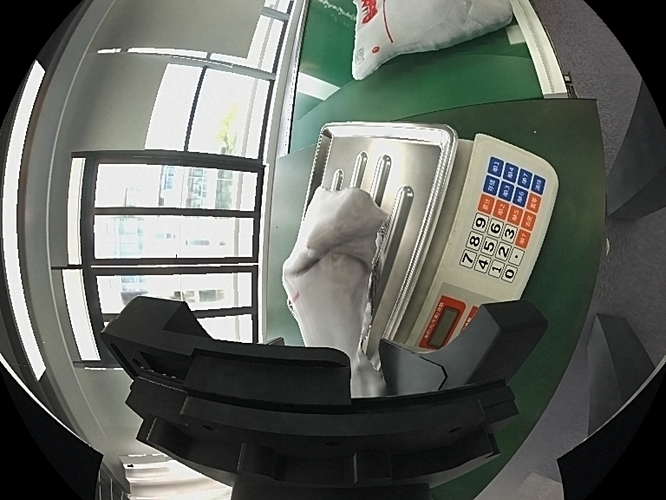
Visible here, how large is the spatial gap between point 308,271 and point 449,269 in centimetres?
14.5

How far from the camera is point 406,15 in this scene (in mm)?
277

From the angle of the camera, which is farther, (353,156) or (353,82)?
(353,82)

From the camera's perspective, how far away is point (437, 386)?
0.225 ft

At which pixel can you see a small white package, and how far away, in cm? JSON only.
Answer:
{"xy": [324, 285], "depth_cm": 23.0}

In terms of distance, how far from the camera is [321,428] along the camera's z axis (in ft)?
0.091

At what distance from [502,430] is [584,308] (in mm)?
183

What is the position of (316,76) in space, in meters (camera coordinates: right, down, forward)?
(-0.058, -0.596, 0.694)

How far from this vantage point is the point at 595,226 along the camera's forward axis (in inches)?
5.43

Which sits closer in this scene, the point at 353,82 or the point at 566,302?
the point at 566,302

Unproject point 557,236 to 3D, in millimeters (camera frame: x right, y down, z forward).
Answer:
(230, -14, 175)

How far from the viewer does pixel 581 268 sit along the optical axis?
0.152 m

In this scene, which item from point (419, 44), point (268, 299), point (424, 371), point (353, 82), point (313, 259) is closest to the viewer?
point (424, 371)

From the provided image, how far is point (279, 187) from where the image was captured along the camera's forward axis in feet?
2.358

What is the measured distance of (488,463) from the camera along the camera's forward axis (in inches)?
7.74

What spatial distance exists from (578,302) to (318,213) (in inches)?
11.61

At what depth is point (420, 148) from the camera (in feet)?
0.740

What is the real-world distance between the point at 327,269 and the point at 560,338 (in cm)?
26.7
